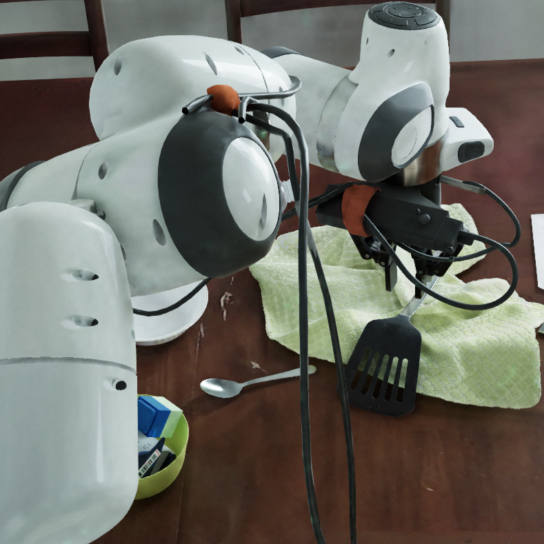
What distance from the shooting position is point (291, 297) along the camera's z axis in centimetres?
156.8

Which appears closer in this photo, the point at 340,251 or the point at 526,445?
the point at 526,445

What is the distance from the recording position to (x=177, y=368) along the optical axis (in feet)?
4.981

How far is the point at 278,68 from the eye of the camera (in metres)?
1.033

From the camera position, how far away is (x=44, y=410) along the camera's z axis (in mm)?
756

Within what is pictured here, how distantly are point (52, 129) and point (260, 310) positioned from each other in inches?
19.58

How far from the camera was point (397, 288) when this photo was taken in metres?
1.551

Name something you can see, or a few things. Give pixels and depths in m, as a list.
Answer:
- metal spoon [220,385]: 1.487 m
- spatula [390,335]: 1.461 m

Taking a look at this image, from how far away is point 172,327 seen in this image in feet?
5.137

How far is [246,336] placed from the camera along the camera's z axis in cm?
154.9

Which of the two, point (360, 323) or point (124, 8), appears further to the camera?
point (124, 8)

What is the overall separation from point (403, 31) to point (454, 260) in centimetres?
24.3

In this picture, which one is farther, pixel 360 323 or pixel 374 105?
pixel 360 323

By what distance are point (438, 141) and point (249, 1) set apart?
1.173 meters

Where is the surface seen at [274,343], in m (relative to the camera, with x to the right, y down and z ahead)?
(0.003, 0.083, 1.537)

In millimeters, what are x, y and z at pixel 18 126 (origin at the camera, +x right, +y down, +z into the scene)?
(-361, -208, 1902)

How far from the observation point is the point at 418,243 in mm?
1297

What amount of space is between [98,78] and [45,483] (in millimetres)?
326
